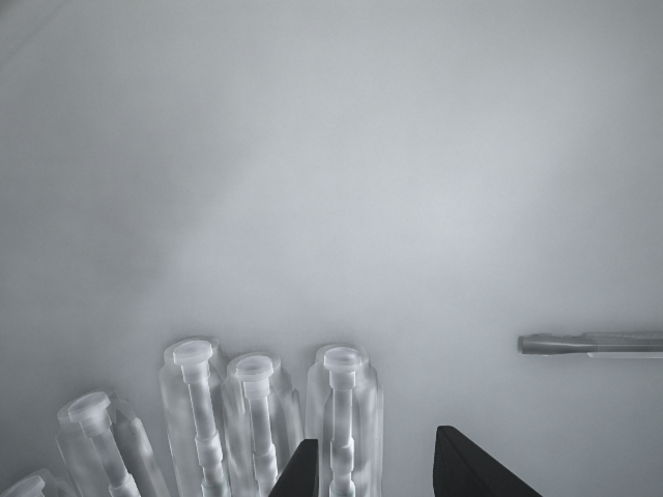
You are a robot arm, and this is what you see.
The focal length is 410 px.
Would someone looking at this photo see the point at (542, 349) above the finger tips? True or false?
true
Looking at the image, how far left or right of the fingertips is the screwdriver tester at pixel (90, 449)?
left 0.063 m
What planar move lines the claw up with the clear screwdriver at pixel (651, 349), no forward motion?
right 0.068 m and up 0.011 m
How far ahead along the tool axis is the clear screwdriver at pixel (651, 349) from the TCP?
0.022 m
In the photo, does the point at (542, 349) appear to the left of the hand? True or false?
false
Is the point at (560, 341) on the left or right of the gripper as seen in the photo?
right
